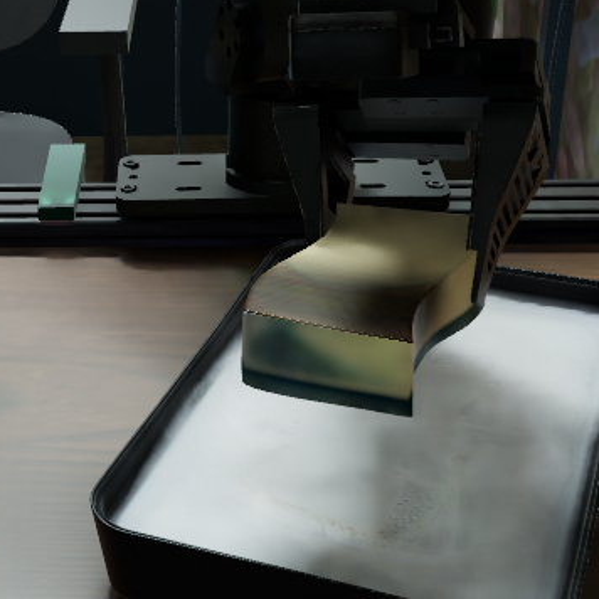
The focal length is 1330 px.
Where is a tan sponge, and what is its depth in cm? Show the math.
Pixel: (394, 283)
Edges: (252, 285), (471, 321)
Size in pixels = sqrt((471 - 252)^2 + (321 - 285)^2) = 222 px
Actual size: about 9.0 cm
Distance from the camera = focal length * actual size / size in pixels = 1330 * 9.0 / 222 = 53.9 cm
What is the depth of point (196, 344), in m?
0.705
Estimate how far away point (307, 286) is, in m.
0.501
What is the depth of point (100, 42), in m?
1.369
